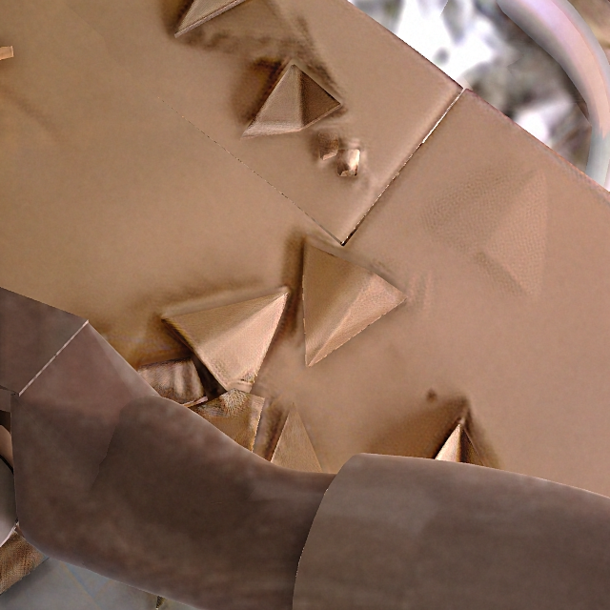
Q: What depth does the camera see the cardboard offcut at (335, 288) at? Give it in meters. Leave out the unit.
A: 1.140
Q: I'm checking: the surface at (340, 123) further than 2.6m from the camera? Answer yes or no.
A: No.
Q: camera to the surface at (536, 534) distance pls
Give it in meters. Leave out the unit.
A: 0.824
